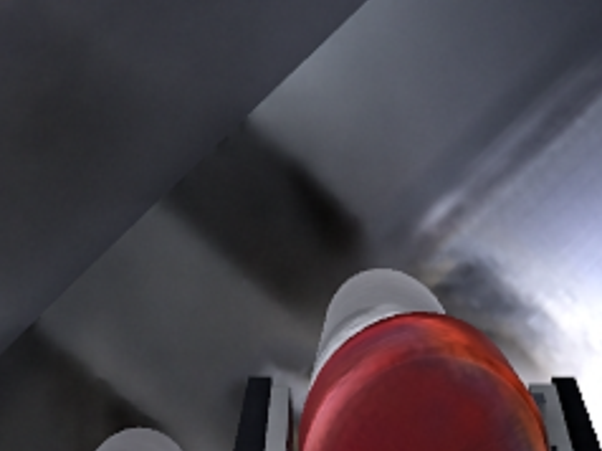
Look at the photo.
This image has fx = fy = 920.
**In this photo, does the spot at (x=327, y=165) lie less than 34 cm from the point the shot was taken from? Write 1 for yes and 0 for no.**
1

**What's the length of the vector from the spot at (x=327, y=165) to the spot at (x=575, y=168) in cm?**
7.0 cm

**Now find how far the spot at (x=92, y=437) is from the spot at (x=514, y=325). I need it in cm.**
12.4 cm

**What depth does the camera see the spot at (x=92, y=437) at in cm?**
26.9 cm

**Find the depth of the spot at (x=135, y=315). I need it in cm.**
26.6 cm

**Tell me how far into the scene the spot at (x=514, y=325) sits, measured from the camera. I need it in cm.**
26.0 cm

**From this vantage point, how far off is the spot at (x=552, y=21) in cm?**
25.4 cm

